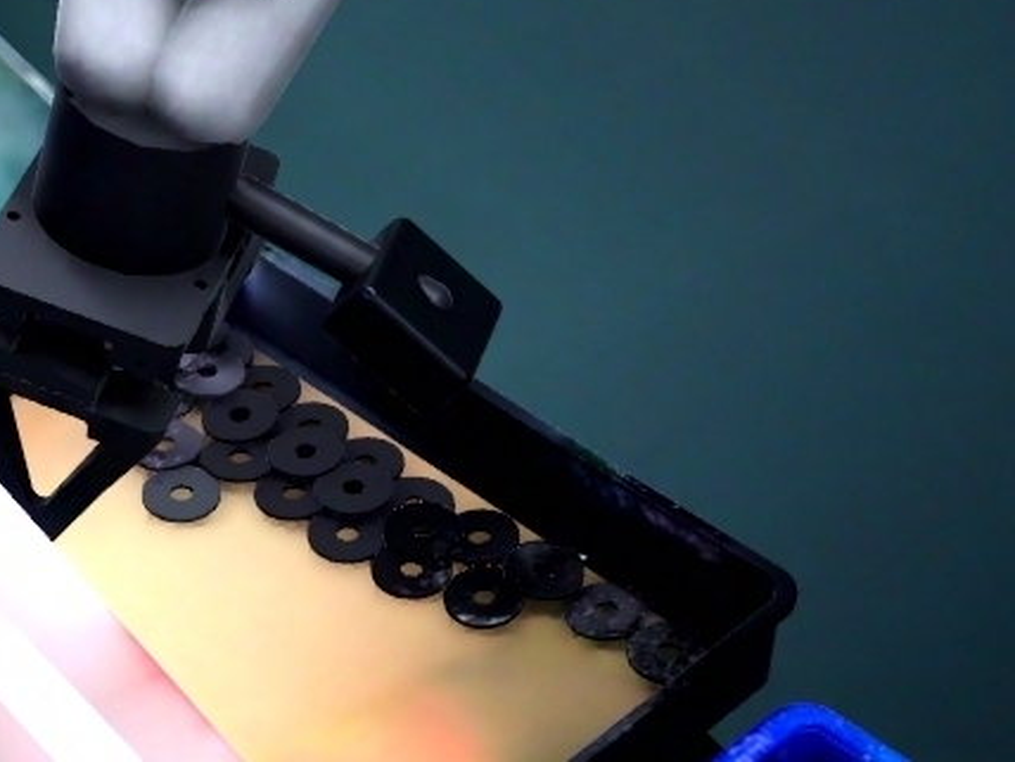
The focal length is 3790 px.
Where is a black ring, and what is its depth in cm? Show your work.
Location: (615, 627)
Edges: (564, 611), (647, 611)
Apparent size = 647 - 564 = 83 px
Real size: about 2.9 cm
Depth = focal length * real size / apparent size = 3790 * 2.9 / 83 = 132.4 cm
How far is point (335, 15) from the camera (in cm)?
286.1
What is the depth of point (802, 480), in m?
2.462
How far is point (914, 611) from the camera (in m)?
2.370
